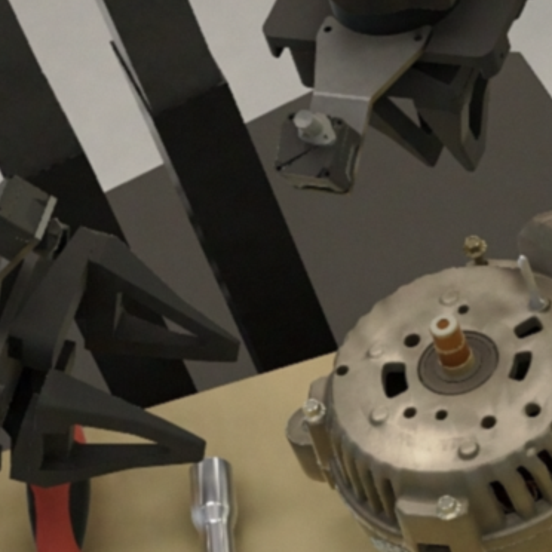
Measured from the camera, the alternator housing at (450, 432) is one hundred thirty-nine centimetres away.
The distance separating the long silver extension bar at (217, 548) and the alternator housing at (450, 432) is roughly eighteen centimetres.
The scene depth at the point at (508, 491) is one hundred thirty-nine centimetres.
Of the long silver extension bar at (217, 548) and the point at (502, 174), the more distant from the viewpoint is the point at (502, 174).
The point at (192, 190) lies at roughly two hundred four centimetres from the camera.
From where the picture was taken, the point at (503, 284) is about one hundred forty-four centimetres away.
The segment joining the point at (368, 80) and the point at (28, 64) has a length of sixty-three centimetres.
